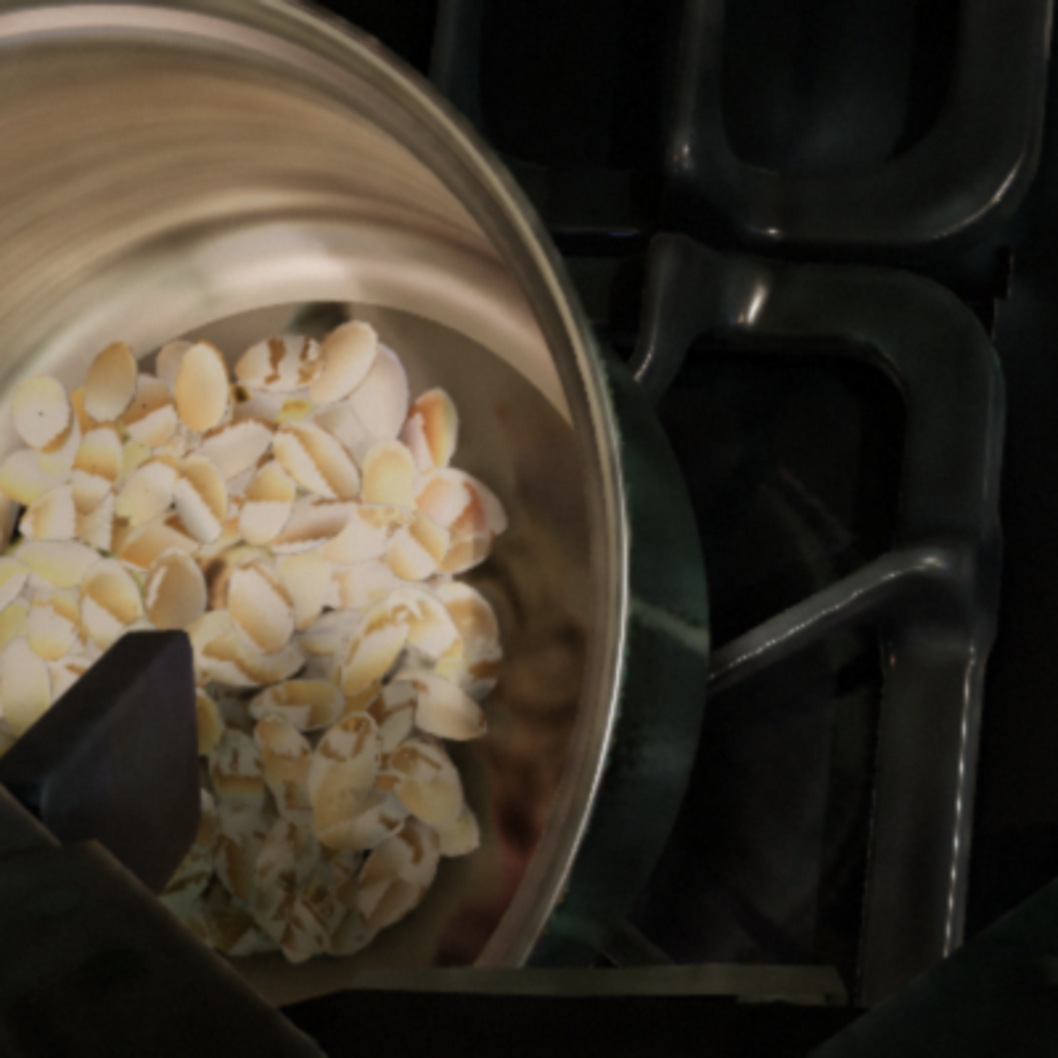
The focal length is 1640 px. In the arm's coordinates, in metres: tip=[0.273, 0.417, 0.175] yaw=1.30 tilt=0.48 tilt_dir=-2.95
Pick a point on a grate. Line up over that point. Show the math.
Grate: pixel (948, 408)
Where the gripper would land: (853, 739)
Error right in the image ~ 0.022 m
Error up in the image ~ 0.062 m
Image right, in the arm's axes = (cos(yaw), sin(yaw)) = (cos(1.30), sin(1.30)) = (0.267, 0.964)
Image up, in the arm's axes = (-sin(yaw), cos(yaw)) = (-0.964, 0.267)
Move = error right * image right + error up * image up = 0.022 * (0.267, 0.964) + 0.062 * (-0.964, 0.267) = (-0.054, 0.038) m
Goal = tip + move = (0.273, 0.417) + (-0.054, 0.038) = (0.219, 0.455) m
Distance to move = sqrt((-0.054)**2 + 0.038**2) = 0.066 m
Lined up already (within 0.02 m)? 0.066 >= 0.02, so no
